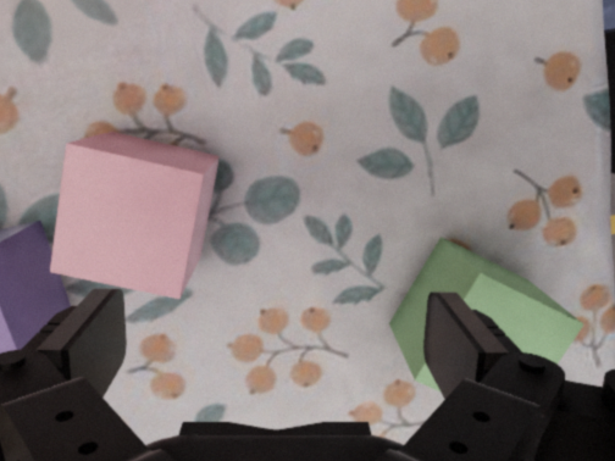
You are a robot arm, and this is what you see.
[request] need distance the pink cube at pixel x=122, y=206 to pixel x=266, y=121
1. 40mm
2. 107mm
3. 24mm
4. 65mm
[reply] 2.
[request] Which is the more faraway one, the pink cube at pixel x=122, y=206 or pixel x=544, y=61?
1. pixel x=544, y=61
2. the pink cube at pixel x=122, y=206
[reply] 1.
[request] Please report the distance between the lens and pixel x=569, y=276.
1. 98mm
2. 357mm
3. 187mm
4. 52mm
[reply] 2.
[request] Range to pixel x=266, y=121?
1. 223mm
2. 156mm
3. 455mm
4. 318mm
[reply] 4.
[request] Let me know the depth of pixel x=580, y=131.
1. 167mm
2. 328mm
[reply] 2.
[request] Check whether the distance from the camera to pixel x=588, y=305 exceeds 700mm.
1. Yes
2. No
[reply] 2.
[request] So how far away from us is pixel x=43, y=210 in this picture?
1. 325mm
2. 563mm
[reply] 1.
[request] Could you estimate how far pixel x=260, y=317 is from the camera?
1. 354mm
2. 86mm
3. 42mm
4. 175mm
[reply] 1.
